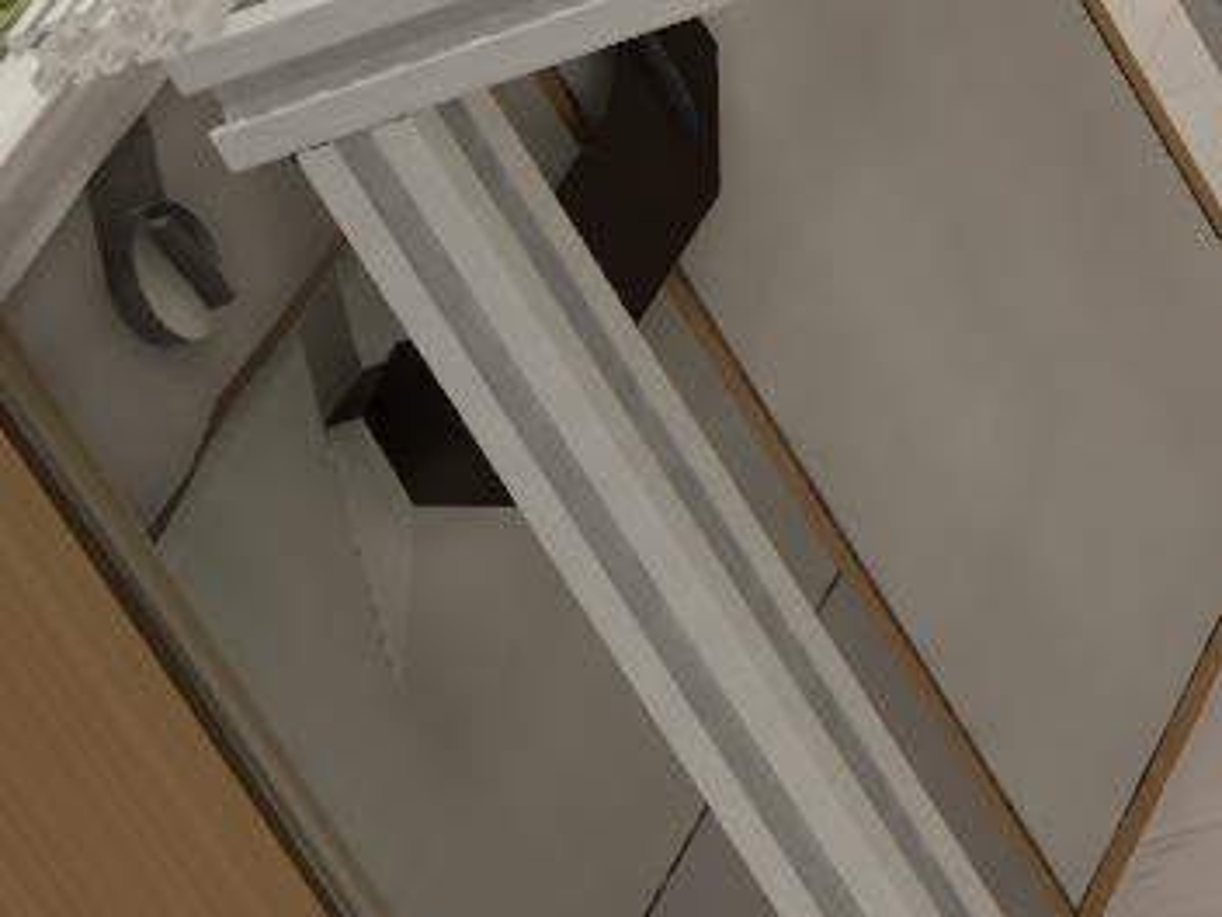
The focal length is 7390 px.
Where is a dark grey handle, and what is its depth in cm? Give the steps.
Position in the image: (192, 293)
Opposite edges: (140, 208), (191, 343)
Apparent span = √((191 - 140)² + (343 - 208)²) = 144 px
Real span ≈ 4.2 cm
Distance from the camera = focal length · real span / apparent span = 7390 · 4.2 / 144 = 215.5 cm
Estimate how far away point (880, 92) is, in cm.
253.6
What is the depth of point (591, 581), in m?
2.07
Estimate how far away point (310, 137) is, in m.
2.01
